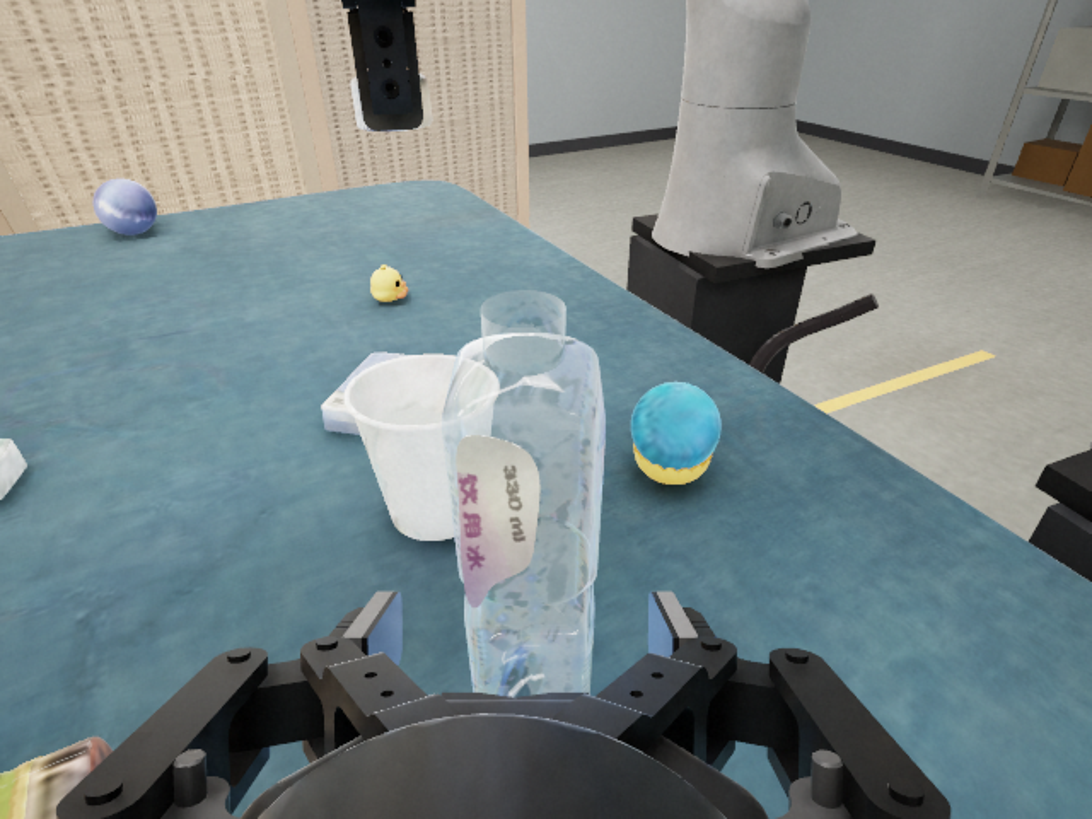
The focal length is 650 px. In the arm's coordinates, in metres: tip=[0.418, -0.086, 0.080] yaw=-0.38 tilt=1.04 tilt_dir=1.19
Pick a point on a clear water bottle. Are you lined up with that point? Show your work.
Clear water bottle: at (512, 572)
Spot straight below the gripper: (530, 762)
Offset right in the picture ≈ -0.004 m
Offset up in the picture ≈ 0.013 m
Picture right, in the arm's axes = (cos(yaw), sin(yaw)) = (cos(-0.38), sin(-0.38)) = (0.929, -0.371)
Picture up, in the arm's axes = (-sin(yaw), cos(yaw)) = (0.371, 0.929)
Move = offset right · picture right + offset up · picture up = -0.004 · (0.929, -0.371) + 0.013 · (0.371, 0.929) = (0.001, 0.014) m
Goal = tip + move = (0.418, -0.086) + (0.001, 0.014) = (0.419, -0.072) m
Length of the move = √(0.001² + 0.014²) = 0.014 m
Lined up (within 0.02 m)? 0.014 < 0.02, so yes
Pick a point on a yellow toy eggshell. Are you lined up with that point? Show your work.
Yellow toy eggshell: at (650, 470)
Spot straight below the gripper: (530, 762)
Offset right in the picture ≈ 0.067 m
Offset up in the picture ≈ 0.159 m
Picture right, in the arm's axes = (cos(yaw), sin(yaw)) = (cos(-0.38), sin(-0.38)) = (0.929, -0.371)
Picture up, in the arm's axes = (-sin(yaw), cos(yaw)) = (0.371, 0.929)
Move = offset right · picture right + offset up · picture up = 0.067 · (0.929, -0.371) + 0.159 · (0.371, 0.929) = (0.121, 0.123) m
Goal = tip + move = (0.418, -0.086) + (0.121, 0.123) = (0.539, 0.037) m
Length of the move = √(0.121² + 0.123²) = 0.173 m
Lined up (within 0.02 m)? 0.173 ≥ 0.02, so no
